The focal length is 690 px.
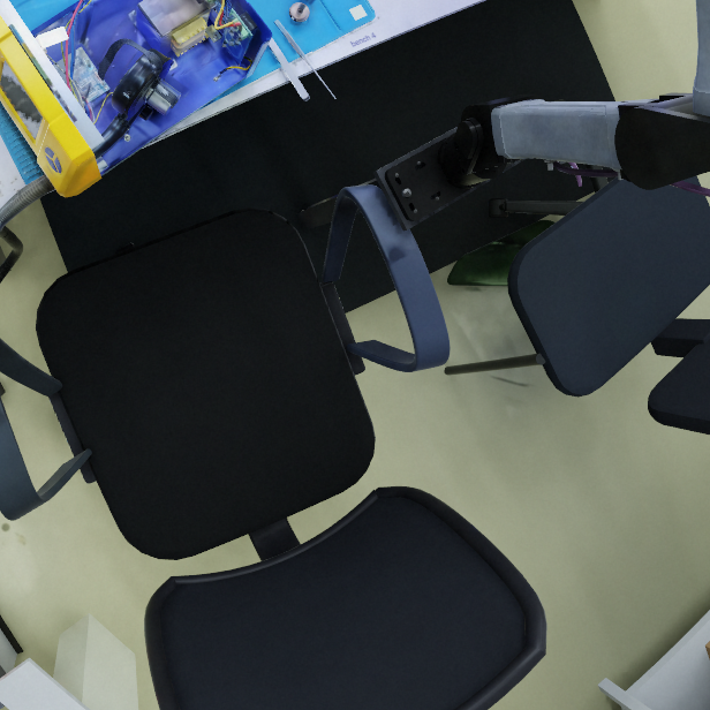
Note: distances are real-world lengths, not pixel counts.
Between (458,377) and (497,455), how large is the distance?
242mm

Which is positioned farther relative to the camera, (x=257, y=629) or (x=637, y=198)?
(x=637, y=198)

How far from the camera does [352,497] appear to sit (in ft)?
5.326

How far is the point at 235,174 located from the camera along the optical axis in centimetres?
145.3

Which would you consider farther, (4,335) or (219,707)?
(4,335)

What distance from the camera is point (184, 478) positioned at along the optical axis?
1.035 metres

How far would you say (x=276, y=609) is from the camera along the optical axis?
890 millimetres

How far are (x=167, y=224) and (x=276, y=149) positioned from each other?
29.6 centimetres

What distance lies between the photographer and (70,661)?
1.279 m

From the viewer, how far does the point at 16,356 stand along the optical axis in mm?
829

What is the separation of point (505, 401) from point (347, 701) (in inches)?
44.02

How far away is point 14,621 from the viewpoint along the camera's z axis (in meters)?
1.402

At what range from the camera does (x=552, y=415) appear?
178.3 cm

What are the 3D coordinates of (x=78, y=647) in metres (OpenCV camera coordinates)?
(-0.558, 0.653, 1.318)

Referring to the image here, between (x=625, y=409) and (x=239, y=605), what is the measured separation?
4.365 feet

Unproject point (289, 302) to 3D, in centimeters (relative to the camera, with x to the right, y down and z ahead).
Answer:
(-10.0, -8.1, 105.8)

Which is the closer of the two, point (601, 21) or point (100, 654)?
point (100, 654)
